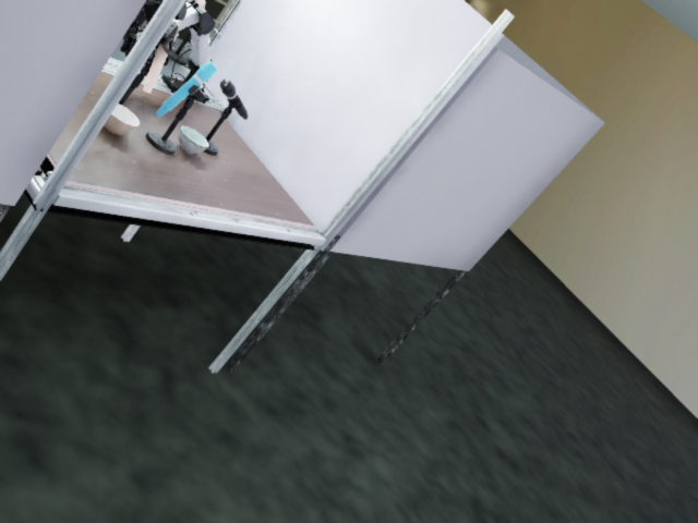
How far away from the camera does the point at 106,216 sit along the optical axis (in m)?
2.279

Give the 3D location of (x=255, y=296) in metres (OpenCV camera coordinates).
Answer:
(-0.457, 0.174, 4.072)

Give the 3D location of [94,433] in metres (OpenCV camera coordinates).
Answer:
(-0.806, 0.544, 2.631)

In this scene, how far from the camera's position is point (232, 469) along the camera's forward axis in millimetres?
2940

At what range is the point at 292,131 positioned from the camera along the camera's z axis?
10.612ft

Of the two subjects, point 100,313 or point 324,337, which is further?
point 324,337

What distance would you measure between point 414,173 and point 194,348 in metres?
1.138

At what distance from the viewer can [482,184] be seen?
3.551 meters

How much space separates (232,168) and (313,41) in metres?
0.637

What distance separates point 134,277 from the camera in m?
3.493

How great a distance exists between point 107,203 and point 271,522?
4.220 ft

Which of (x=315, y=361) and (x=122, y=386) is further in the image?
(x=315, y=361)

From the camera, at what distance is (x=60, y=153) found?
2.220 metres

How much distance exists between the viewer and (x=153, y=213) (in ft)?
7.713

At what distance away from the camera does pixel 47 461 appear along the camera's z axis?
2.418m

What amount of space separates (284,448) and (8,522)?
1.244 metres

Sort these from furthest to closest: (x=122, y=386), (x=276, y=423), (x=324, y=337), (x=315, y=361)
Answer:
(x=324, y=337) → (x=315, y=361) → (x=276, y=423) → (x=122, y=386)
